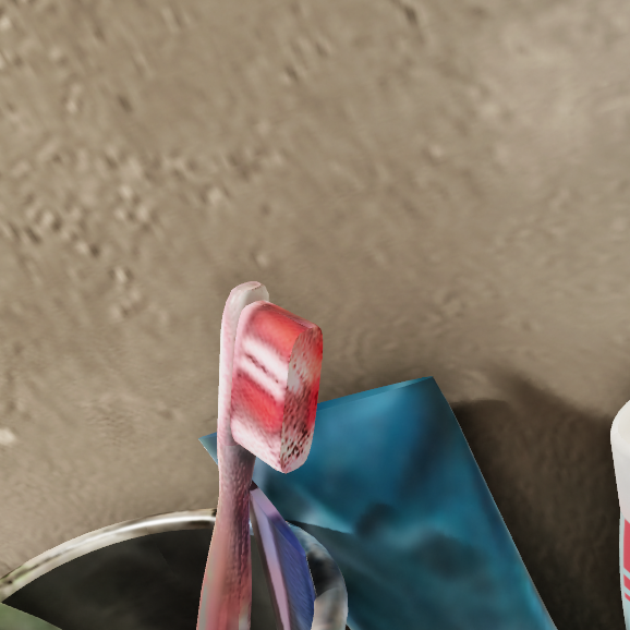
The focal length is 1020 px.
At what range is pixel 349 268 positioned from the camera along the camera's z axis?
18.7cm

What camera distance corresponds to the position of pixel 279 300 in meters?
0.192

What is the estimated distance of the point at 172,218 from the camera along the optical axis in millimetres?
179

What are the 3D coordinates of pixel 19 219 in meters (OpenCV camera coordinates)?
(-0.053, -0.017, 0.179)

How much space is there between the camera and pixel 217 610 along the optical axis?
18.7 centimetres

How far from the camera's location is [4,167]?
17.2 cm

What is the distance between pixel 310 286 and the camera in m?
0.190

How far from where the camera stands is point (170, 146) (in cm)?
17.0

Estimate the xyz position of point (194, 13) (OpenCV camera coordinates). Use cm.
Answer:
(-1.9, -4.6, 15.5)

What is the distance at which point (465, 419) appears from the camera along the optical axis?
8.36 inches

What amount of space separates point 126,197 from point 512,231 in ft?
0.221

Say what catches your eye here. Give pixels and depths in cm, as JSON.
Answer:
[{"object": "pink toothbrush", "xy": [253, 372], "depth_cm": 16.2}]
